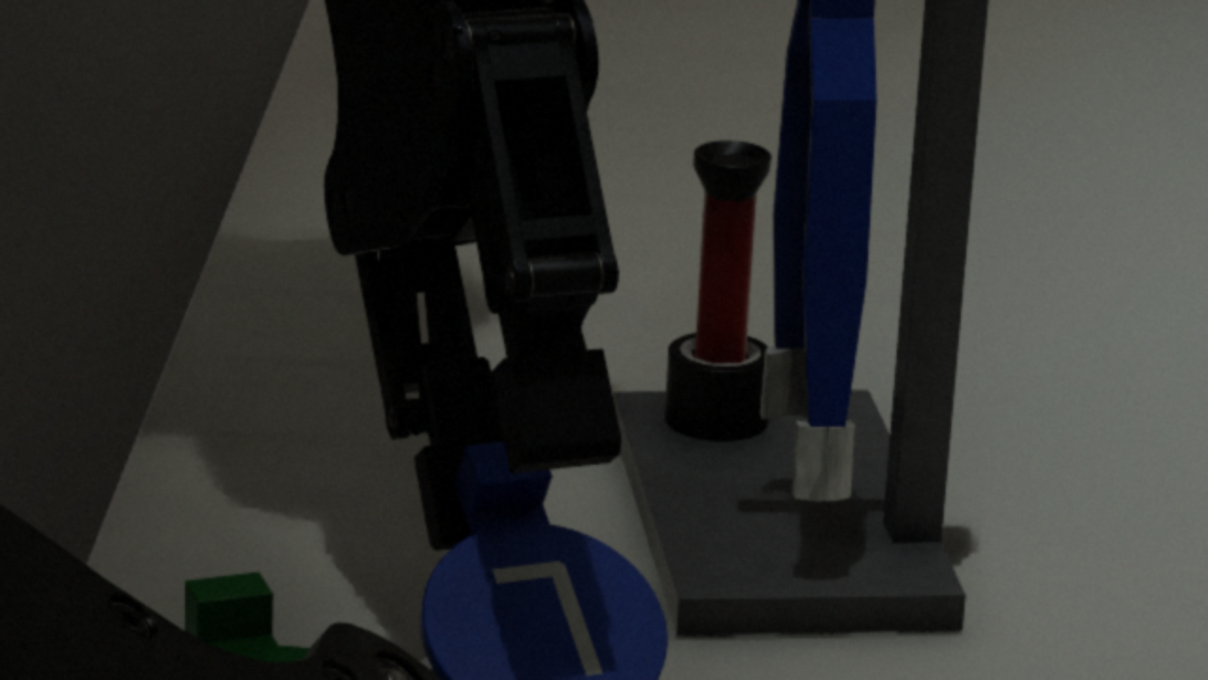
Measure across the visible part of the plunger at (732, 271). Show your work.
True size: about 4.6 cm
Edge pixels: (732, 142), (732, 362)
Size in the image = 362 - 142 = 220 px
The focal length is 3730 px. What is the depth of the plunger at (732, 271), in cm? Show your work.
Distance = focal length * true size / size in the image = 3730 * 4.6 / 220 = 78.0 cm
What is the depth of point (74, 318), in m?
1.19
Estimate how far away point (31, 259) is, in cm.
118.4
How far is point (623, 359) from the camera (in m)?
0.84
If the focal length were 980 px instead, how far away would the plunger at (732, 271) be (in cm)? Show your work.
Distance = focal length * true size / size in the image = 980 * 4.6 / 220 = 20.5 cm
